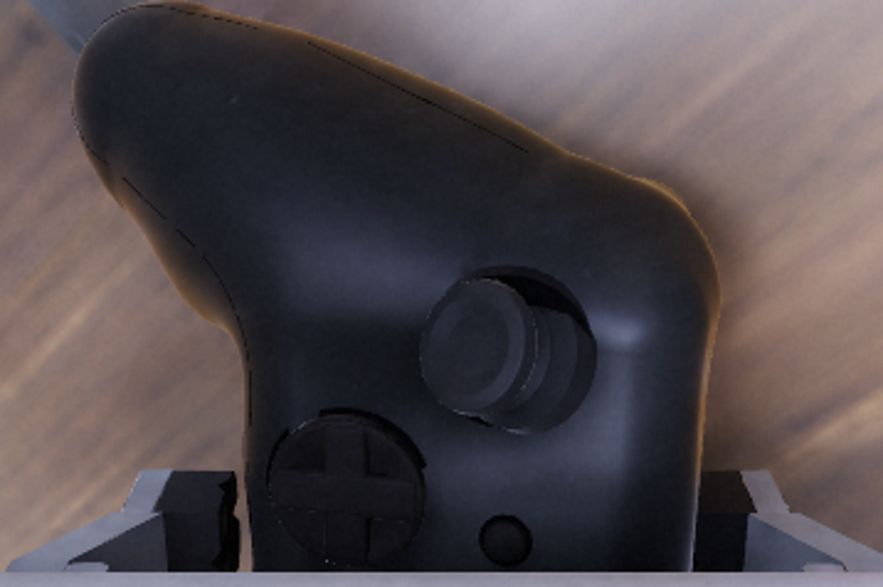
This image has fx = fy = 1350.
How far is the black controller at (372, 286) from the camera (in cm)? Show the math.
Real size ~ 7.8 cm
Edge pixels: (172, 286), (719, 286)
Size in the image = 719 - 172 = 547 px
Distance from the camera = focal length * real size / size in the image = 1350 * 7.8 / 547 = 19.3 cm
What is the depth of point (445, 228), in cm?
17.6
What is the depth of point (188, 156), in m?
0.18
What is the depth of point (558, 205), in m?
0.18
